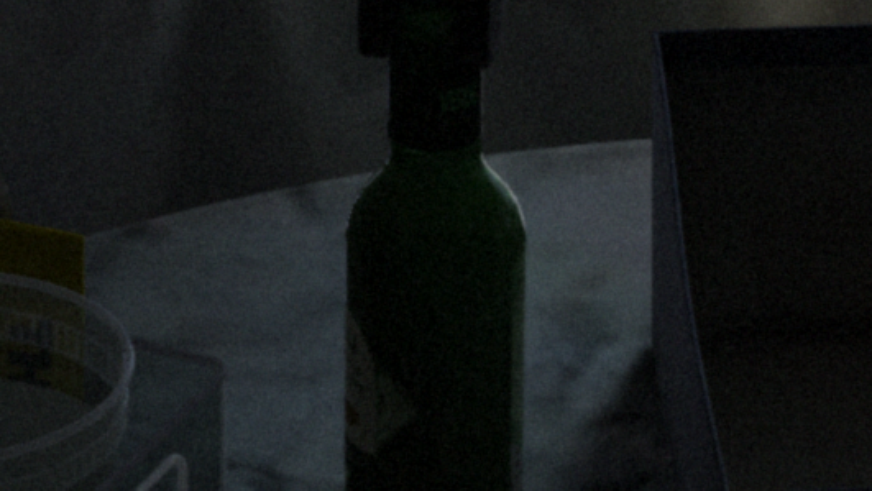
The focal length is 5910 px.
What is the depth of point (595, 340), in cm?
199.6
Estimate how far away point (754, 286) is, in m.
1.989
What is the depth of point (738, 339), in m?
1.994
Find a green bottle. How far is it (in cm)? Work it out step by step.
Position in the image: (403, 311)
Endpoints: (344, 237), (525, 237)
Span in the image = 525 - 344 = 181 px
Real span: about 4.8 cm
Depth = focal length * real span / span in the image = 5910 * 4.8 / 181 = 156.7 cm
